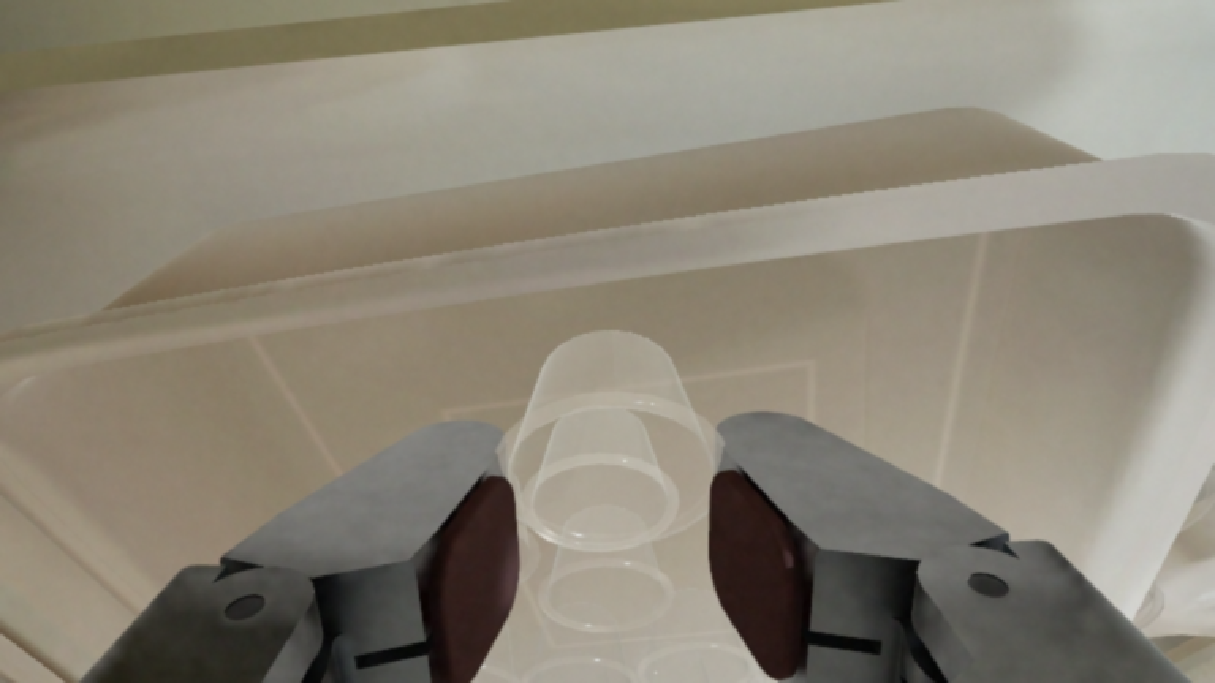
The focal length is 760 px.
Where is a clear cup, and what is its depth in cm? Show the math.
Position in the image: (617, 416)
Edges: (545, 363), (660, 539)
Size in the image = √((660 - 545)² + (539 - 363)²) = 210 px
True size ≈ 4.4 cm
Depth = focal length · true size / size in the image = 760 · 4.4 / 210 = 15.9 cm
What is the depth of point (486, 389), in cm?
22.8
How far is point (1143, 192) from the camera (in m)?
0.115
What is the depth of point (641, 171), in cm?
16.7
